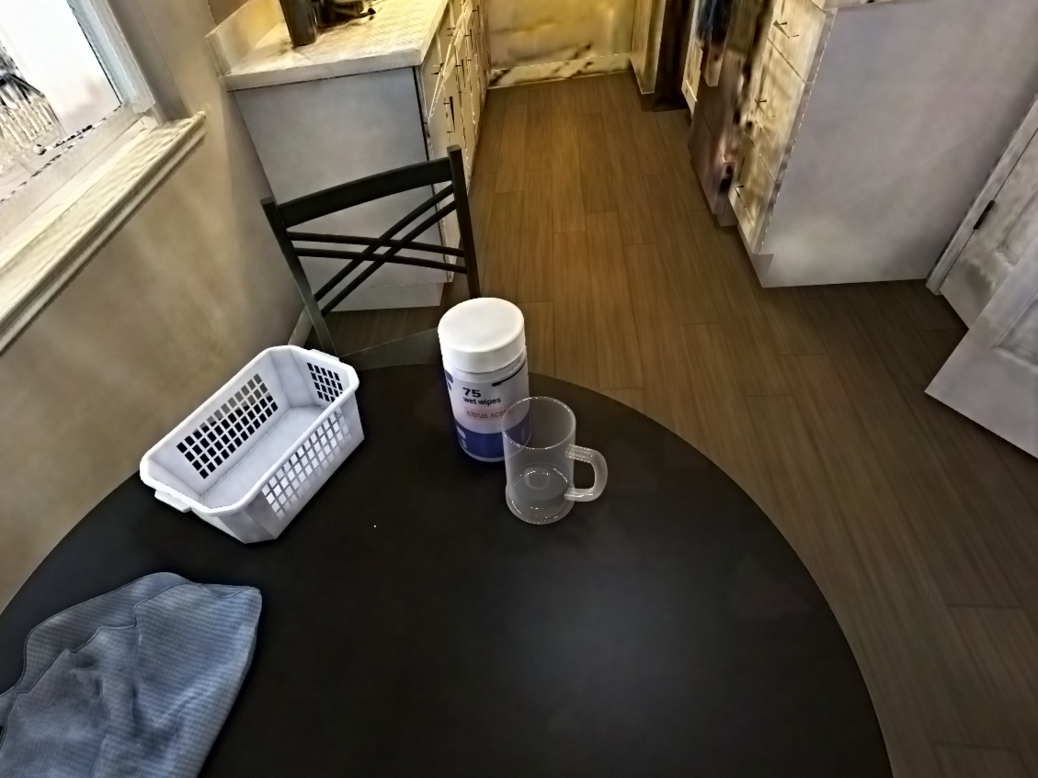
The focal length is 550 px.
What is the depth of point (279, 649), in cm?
66.2
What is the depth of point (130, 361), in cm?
135.9
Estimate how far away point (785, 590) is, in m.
0.621
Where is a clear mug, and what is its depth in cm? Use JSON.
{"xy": [542, 454], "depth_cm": 61.2}
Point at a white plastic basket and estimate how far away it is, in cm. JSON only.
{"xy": [255, 493], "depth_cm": 67.5}
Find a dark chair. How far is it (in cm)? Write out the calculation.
Position in the image: (369, 189)
Opposite edges: (294, 279), (472, 229)
Apparent size = √((472 − 294)² + (279 − 229)²) = 185 px
Actual size ≈ 44.0 cm
Depth = focal length × actual size / apparent size = 550 × 44.0 / 185 = 130.8 cm
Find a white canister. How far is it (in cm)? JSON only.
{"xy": [469, 341], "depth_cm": 65.1}
